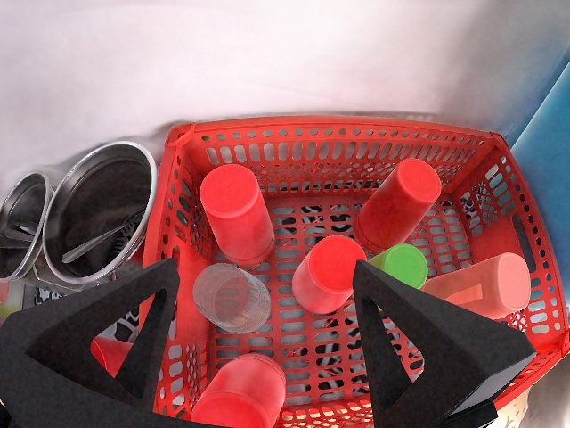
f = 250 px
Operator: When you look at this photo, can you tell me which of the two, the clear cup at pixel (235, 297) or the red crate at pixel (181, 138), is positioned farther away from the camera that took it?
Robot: red crate
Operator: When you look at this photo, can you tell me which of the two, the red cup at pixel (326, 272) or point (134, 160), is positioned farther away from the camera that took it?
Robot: point (134, 160)
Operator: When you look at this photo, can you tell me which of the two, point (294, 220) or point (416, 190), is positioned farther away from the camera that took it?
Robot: point (294, 220)
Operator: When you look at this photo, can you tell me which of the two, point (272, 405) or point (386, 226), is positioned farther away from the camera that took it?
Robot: point (386, 226)
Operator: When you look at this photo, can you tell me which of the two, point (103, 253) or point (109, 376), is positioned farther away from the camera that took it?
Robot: point (103, 253)
